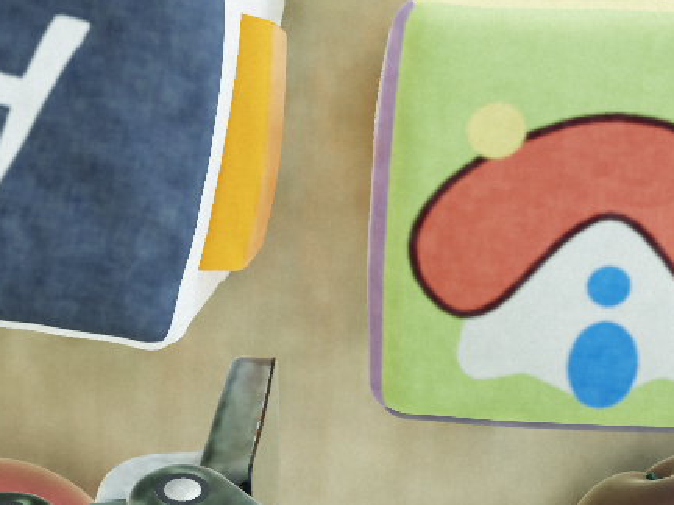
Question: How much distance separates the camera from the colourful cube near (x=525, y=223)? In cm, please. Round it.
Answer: Roughly 18 centimeters.

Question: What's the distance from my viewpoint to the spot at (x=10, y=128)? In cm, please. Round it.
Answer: Roughly 18 centimeters.

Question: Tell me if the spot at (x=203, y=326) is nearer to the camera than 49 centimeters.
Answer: Yes.

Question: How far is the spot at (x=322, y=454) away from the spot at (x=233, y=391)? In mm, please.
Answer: Roughly 134 millimeters.

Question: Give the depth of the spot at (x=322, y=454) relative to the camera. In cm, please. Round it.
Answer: Roughly 27 centimeters.

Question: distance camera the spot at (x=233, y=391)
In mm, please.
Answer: Roughly 141 millimeters.

